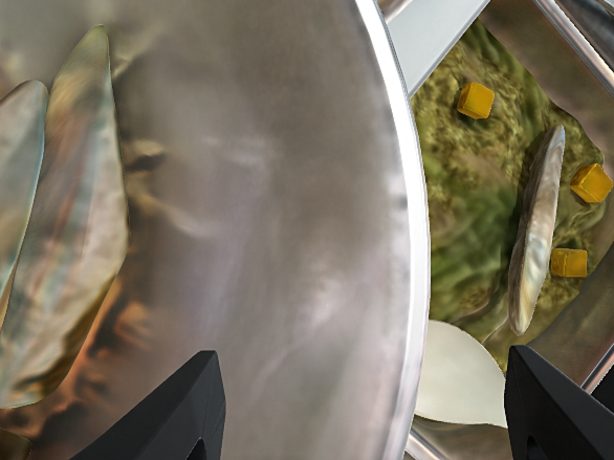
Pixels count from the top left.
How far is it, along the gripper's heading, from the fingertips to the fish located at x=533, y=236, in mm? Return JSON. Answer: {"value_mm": 221}
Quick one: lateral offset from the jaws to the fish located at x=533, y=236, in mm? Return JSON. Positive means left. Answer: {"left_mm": -103}
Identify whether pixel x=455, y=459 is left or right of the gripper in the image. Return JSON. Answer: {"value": "right"}
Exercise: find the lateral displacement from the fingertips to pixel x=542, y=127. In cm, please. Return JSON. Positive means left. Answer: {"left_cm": -12}
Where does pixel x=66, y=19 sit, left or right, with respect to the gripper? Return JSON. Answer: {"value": "left"}
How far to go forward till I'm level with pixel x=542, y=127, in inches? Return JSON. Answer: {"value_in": 12}
